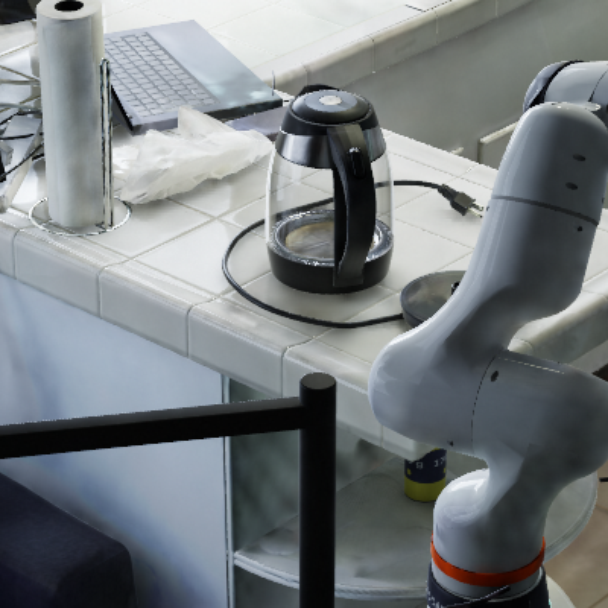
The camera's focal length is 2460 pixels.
Could you tell me whether the glass kettle at 339,233 would fit into a gap 0.075 meters wide?

No.

So how far away from us is the white paper towel roll at 69,145 in this picture?

3.09 meters.

Length of the glass kettle at 339,233 (longest side)?

0.25 meters.

